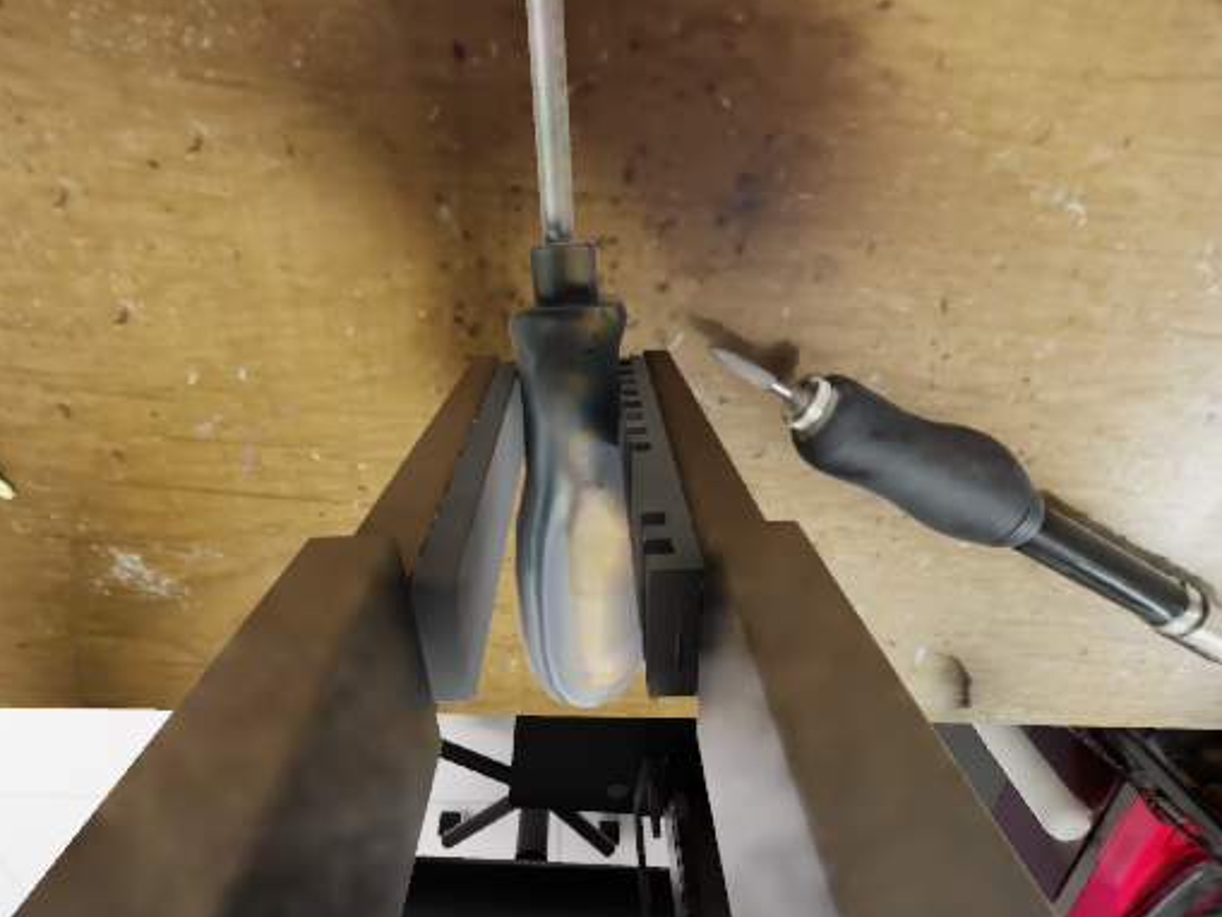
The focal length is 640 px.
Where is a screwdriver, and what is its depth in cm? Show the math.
Location: (562, 342)
Edges: (509, 327), (626, 322)
Span in the image = √((626 − 509)² + (327 − 322)²) = 117 px
Physical span ≈ 1.5 cm
Depth = focal length × physical span / span in the image = 640 × 1.5 / 117 = 8.2 cm
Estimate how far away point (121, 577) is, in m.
0.18
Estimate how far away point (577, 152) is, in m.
0.13
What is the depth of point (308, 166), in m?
0.13
